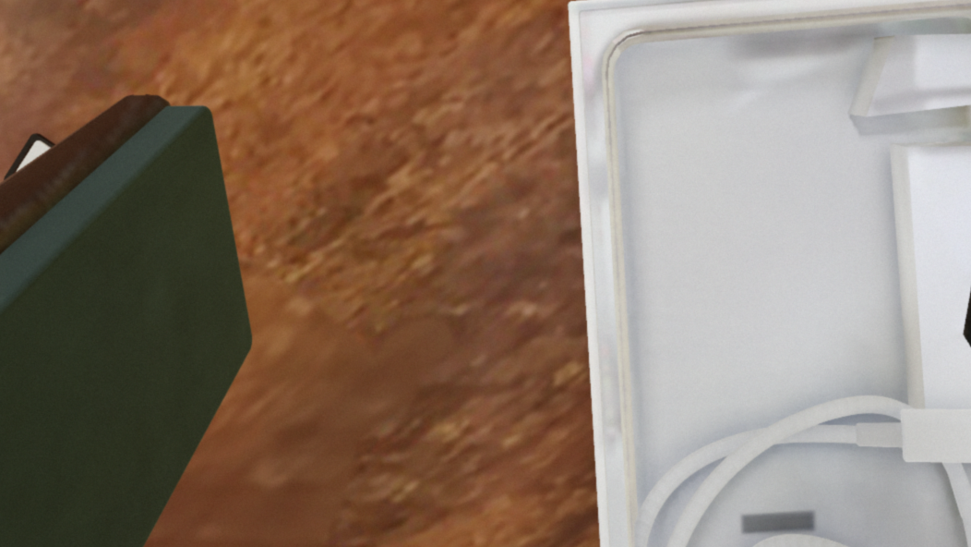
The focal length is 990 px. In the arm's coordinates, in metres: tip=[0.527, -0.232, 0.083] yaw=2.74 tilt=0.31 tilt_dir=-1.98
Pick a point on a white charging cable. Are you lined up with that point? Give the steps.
White charging cable: pixel (966, 444)
Where the gripper would land: (594, 142)
Gap right in the image ≈ 0.072 m
Gap up in the image ≈ -0.060 m
Image right, in the arm's axes = (cos(yaw), sin(yaw)) = (cos(2.74), sin(2.74)) = (-0.920, 0.391)
Image up, in the arm's axes = (-sin(yaw), cos(yaw)) = (-0.391, -0.920)
Move = gap right × image right + gap up × image up = 0.072 × (-0.920, 0.391) + (-0.060) × (-0.391, -0.920) = (-0.043, 0.083) m
Target = tip + move = (0.527, -0.232) + (-0.043, 0.083) = (0.484, -0.149) m
Distance to move = √((-0.043)² + 0.083²) = 0.093 m
Lined up (within 0.02 m)? 0.093 ≥ 0.02, so no
